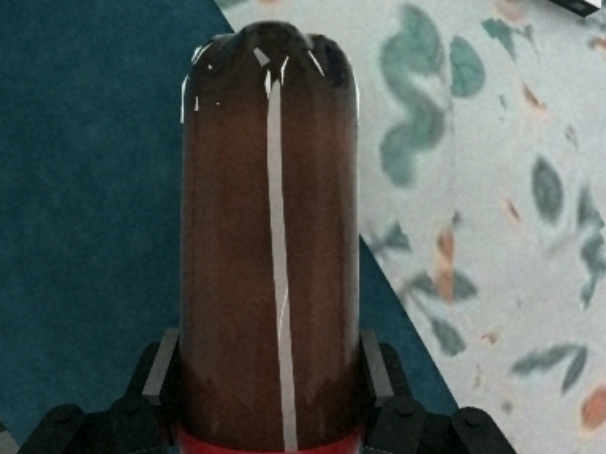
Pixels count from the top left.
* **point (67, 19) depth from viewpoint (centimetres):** 20
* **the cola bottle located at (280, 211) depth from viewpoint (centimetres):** 12
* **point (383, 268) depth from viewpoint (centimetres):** 21
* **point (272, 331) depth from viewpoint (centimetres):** 12
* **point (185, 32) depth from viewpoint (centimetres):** 20
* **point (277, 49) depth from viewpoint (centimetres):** 12
